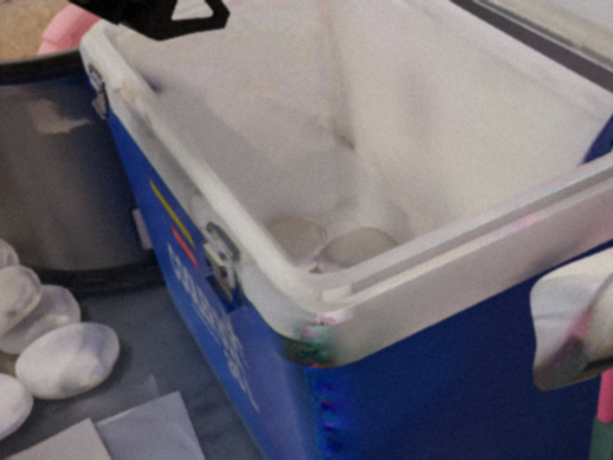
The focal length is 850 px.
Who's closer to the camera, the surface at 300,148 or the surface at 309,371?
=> the surface at 309,371
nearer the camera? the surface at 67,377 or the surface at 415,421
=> the surface at 415,421
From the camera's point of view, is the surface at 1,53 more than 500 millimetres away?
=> yes
